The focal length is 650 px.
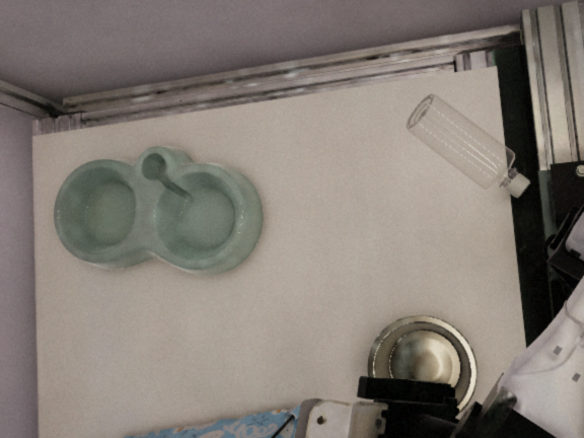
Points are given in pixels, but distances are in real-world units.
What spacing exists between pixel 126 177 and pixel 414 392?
53.3cm

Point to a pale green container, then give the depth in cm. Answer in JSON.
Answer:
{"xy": [126, 222], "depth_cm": 96.3}

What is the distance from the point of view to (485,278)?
31.86 inches

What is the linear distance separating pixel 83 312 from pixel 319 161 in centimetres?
42.1

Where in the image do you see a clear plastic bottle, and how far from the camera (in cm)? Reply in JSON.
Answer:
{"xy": [437, 119], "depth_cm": 78.9}

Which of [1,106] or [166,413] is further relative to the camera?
[1,106]

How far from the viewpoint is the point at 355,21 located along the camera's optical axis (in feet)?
2.748

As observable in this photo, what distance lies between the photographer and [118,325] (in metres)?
0.958

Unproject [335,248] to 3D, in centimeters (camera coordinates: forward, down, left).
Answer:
(87.2, 4.0, -5.9)

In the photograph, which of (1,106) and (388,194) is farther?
(1,106)

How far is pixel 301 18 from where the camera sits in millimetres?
820

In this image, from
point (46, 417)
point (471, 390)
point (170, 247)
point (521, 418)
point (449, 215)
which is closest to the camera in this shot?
point (521, 418)

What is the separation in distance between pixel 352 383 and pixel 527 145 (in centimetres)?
38.7

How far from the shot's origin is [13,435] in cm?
96.0

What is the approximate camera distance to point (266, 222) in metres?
0.905

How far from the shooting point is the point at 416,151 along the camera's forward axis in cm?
85.1

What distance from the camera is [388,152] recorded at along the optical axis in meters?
0.862

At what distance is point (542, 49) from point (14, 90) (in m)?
0.761

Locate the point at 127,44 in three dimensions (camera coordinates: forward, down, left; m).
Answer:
(0.870, -0.233, 0.219)
